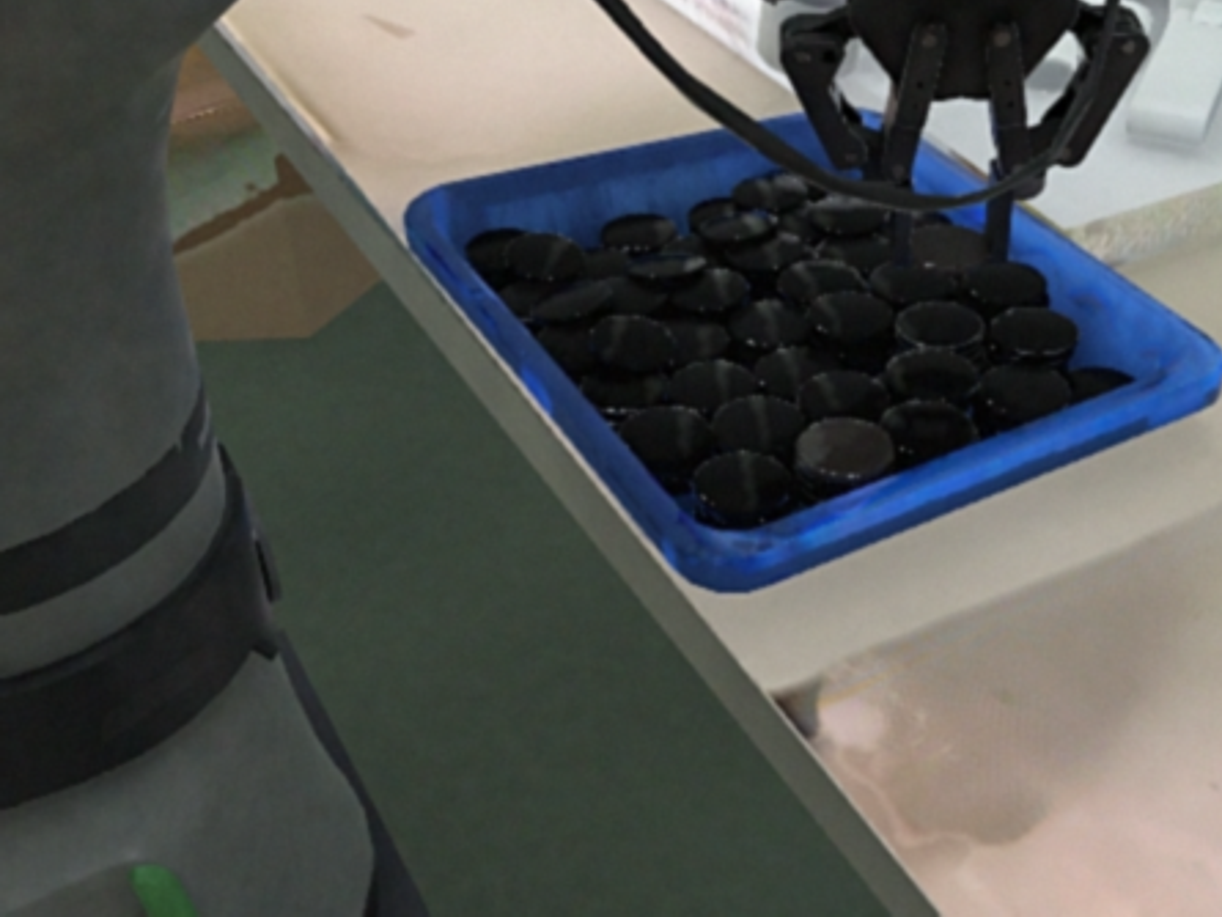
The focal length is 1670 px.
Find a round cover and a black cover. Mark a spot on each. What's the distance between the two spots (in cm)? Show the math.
Round cover: pixel (970, 245), depth ≈ 67.5 cm
Black cover: pixel (630, 295), depth ≈ 73.3 cm
Difference in the image plane ≈ 14.1 cm
Depth difference = 73.3 - 67.5 = 5.8 cm
Straight-line distance = sqrt(difference in the image plane^2 + depth difference^2) = sqrt(14.1^2 + 5.8^2) = 15.2 cm
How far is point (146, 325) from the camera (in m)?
0.358
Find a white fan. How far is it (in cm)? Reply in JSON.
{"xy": [1184, 64], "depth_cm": 82.9}
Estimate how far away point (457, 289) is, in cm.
71.7
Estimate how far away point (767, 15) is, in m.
0.871
